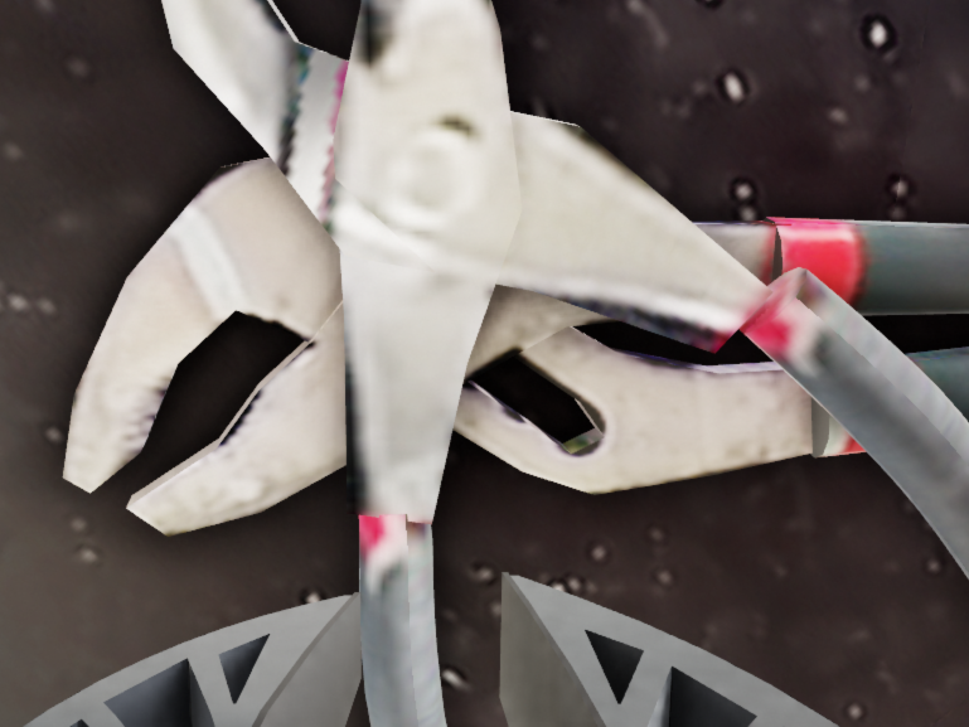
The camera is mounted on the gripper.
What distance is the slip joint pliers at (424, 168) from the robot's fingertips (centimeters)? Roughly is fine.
6 centimeters.

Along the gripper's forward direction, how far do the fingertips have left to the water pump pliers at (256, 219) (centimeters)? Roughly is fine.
3 centimeters.

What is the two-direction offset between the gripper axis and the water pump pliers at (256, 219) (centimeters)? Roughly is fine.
Shift 2 centimeters left and 4 centimeters up.

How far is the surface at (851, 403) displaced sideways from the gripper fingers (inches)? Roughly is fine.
Right by 2 inches.

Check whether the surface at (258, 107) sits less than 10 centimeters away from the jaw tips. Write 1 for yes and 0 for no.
1

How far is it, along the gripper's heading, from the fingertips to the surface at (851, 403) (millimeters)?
25 millimeters.

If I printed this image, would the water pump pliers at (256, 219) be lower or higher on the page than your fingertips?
In the image, the water pump pliers at (256, 219) appears higher than the fingertips.

